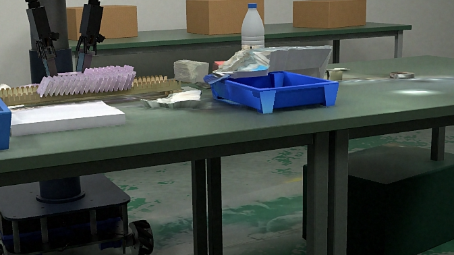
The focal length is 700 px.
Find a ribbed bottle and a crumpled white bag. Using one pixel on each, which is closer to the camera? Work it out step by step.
Ribbed bottle: at (251, 25), depth ≈ 241.5 cm
Crumpled white bag: at (175, 100), depth ≈ 188.1 cm
Compare the depths: 188.1 < 241.5
Closer: crumpled white bag
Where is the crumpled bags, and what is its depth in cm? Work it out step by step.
Pixel: (276, 57)
Edges: (224, 62), (328, 62)
Span in the image = 328 - 224 = 104 px
Actual span ≈ 32.3 cm
Distance from the camera = focal length · actual span / span in the image = 700 · 32.3 / 104 = 217.4 cm
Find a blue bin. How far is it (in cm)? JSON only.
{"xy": [290, 89], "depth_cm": 179.1}
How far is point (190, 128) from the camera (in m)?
1.622
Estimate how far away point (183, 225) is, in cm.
319.4
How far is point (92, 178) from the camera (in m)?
2.977
